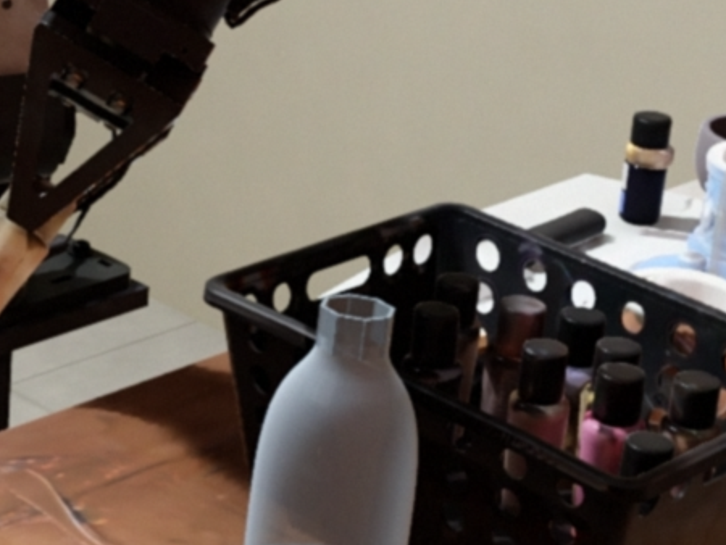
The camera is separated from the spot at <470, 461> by 1.2m.
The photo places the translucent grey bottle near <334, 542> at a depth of 1.0m.
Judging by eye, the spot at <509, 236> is 1.4m from the camera.
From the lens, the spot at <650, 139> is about 1.6m away.
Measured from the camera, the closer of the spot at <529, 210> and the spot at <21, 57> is the spot at <21, 57>.
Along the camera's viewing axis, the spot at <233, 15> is 1.1m out.
